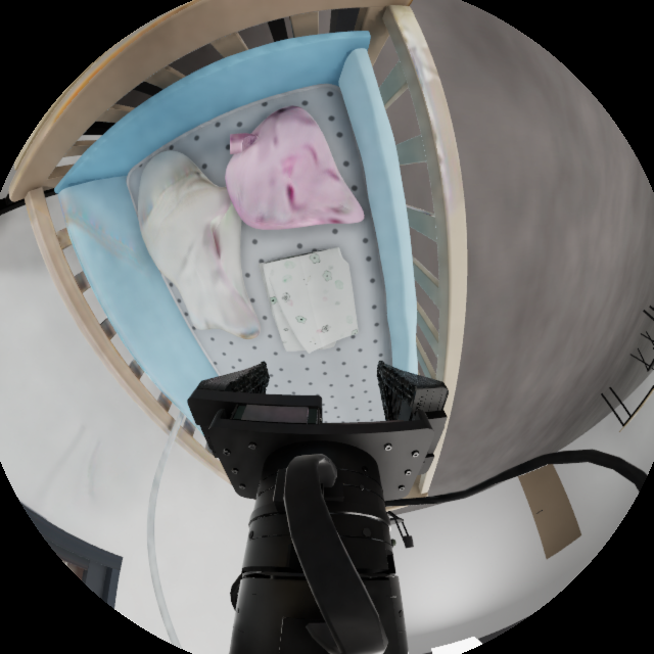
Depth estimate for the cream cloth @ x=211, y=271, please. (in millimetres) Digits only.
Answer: 352
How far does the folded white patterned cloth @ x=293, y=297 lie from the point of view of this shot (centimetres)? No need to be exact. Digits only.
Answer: 41
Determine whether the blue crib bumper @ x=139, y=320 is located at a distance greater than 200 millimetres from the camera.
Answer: yes
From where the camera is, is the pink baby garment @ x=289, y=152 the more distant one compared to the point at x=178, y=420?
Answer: no
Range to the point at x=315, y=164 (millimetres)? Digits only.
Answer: 273
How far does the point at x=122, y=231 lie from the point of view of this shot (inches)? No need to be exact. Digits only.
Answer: 11
